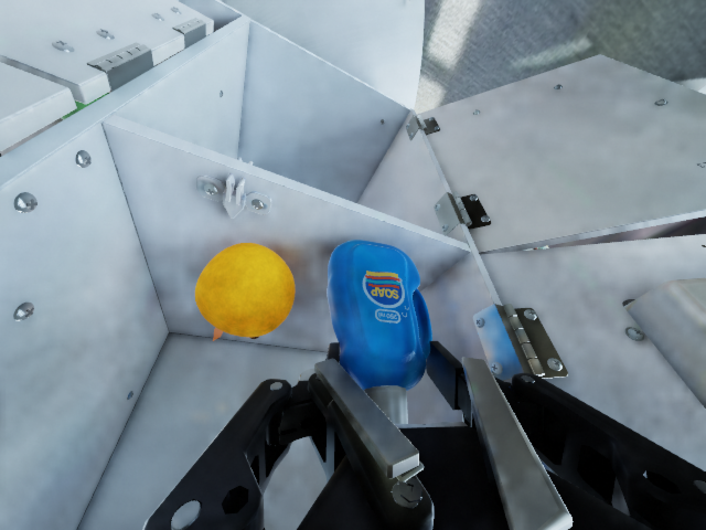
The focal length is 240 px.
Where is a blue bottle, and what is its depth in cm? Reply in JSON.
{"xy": [387, 322], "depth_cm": 13.6}
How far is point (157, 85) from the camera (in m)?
0.149
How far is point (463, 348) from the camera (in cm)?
17.9
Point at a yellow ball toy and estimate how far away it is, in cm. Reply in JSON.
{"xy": [236, 296], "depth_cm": 14.6}
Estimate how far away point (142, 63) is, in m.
0.145
